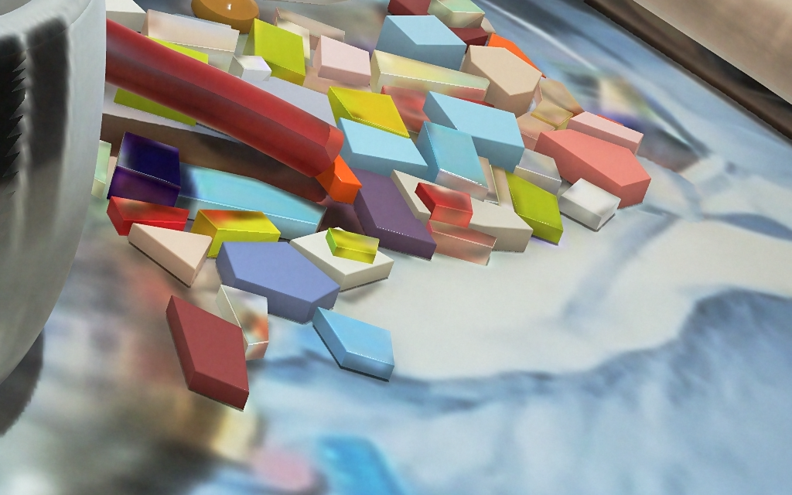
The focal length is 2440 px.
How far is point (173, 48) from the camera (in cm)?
51.3
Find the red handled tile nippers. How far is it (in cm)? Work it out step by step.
Pixel: (282, 133)
Edge pixels: (204, 123), (228, 73)
Span in pixels = √((228 − 204)² + (123 − 73)²) = 55 px
Real span ≈ 1.2 cm
Depth = focal length × real span / span in pixels = 2440 × 1.2 / 55 = 53.2 cm
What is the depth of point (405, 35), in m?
0.55
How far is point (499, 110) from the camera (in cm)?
53.9
